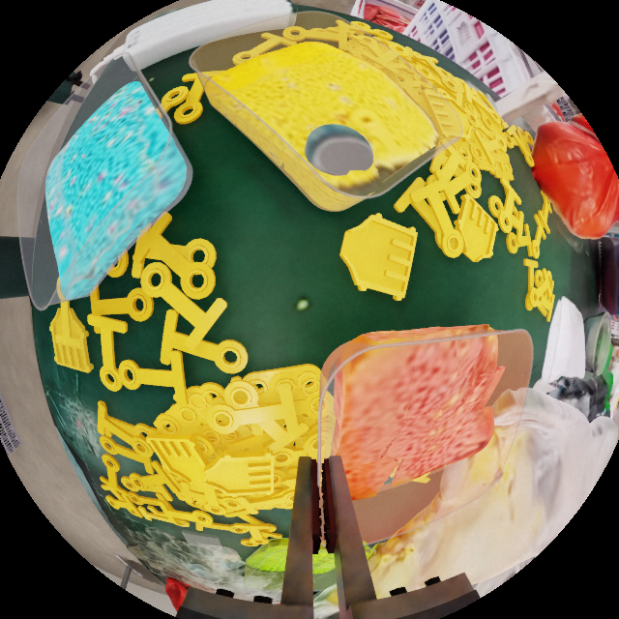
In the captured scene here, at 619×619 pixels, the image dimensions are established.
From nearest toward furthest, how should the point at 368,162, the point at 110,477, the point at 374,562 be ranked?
1. the point at 368,162
2. the point at 110,477
3. the point at 374,562

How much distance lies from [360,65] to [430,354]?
0.190m

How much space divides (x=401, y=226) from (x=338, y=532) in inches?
5.91

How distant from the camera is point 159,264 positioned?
0.362ft

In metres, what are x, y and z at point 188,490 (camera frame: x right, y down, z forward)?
(-0.100, 0.149, 0.130)

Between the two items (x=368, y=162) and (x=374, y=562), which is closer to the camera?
(x=368, y=162)

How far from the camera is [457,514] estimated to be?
0.132m

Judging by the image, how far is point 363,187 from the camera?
3.65 inches

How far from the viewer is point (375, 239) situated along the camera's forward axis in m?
0.130

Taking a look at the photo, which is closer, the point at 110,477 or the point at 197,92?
the point at 197,92

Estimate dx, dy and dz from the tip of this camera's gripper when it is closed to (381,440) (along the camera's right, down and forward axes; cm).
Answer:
(2.9, -1.0, 0.8)

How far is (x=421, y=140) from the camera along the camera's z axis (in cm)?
10.5

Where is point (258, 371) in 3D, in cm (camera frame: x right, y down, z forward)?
(-3.0, 3.7, 13.0)

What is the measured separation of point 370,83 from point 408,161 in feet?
0.229

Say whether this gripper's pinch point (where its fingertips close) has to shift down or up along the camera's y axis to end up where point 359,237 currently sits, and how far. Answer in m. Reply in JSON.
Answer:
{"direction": "up", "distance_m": 0.113}

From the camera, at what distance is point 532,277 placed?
0.529ft

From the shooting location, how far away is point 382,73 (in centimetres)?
9.4

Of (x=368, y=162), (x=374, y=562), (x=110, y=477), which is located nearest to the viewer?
(x=368, y=162)

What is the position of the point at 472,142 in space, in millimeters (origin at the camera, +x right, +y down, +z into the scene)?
(144, -147, 130)

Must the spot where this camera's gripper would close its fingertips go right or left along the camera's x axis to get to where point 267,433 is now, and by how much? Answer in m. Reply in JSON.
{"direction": "left", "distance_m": 0.031}

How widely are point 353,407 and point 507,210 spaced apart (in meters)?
0.212

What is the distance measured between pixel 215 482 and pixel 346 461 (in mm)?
96

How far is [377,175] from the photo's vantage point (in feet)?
0.309

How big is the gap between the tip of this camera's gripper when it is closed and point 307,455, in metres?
0.055

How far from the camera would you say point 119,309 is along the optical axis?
0.360 ft

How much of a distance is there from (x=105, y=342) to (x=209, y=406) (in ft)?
0.270

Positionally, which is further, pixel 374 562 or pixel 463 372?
pixel 374 562
